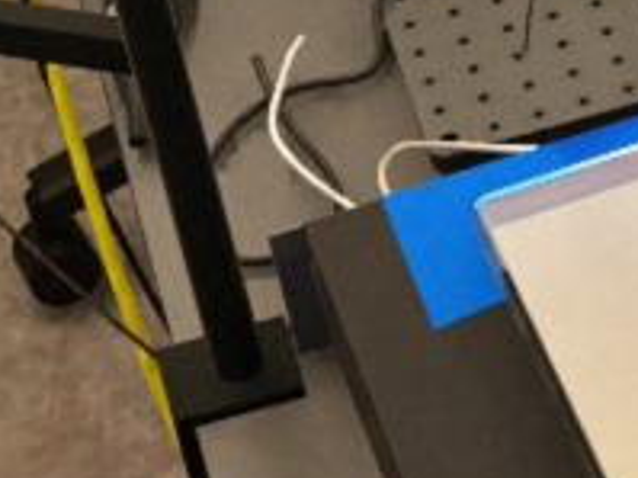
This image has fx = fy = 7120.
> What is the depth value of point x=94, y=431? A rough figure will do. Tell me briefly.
4.9 metres from the camera.
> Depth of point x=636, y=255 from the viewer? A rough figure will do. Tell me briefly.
Roughly 3.6 metres from the viewpoint.
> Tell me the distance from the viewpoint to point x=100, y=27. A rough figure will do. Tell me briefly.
Close to 3.6 metres.
